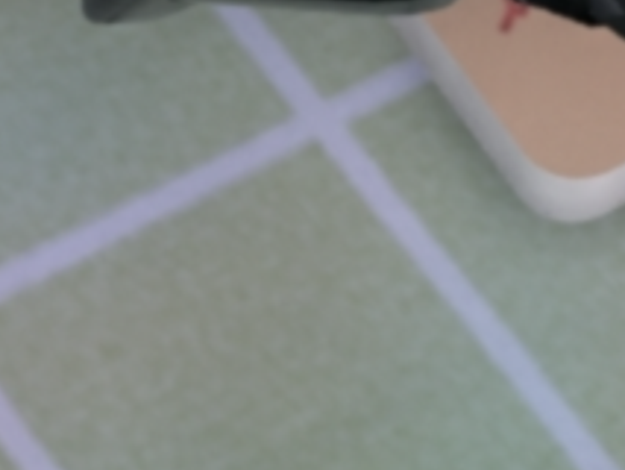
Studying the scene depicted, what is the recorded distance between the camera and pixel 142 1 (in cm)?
51.8

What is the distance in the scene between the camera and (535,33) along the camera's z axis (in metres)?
0.569

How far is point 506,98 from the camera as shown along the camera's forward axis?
0.565m

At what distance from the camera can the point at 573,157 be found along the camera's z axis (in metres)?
0.562

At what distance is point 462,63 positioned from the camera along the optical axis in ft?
1.860

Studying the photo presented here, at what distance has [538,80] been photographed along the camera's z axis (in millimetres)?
566

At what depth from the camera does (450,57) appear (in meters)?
0.568
